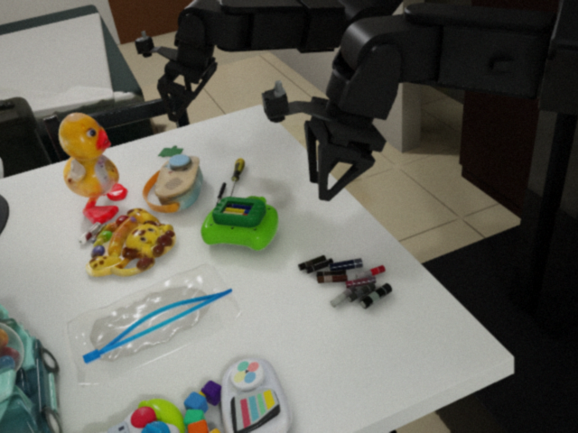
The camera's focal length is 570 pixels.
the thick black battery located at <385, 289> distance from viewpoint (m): 0.783
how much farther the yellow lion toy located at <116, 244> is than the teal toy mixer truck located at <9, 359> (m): 0.250
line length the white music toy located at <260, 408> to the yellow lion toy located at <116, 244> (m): 0.408
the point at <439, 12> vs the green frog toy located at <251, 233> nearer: point at <439, 12>
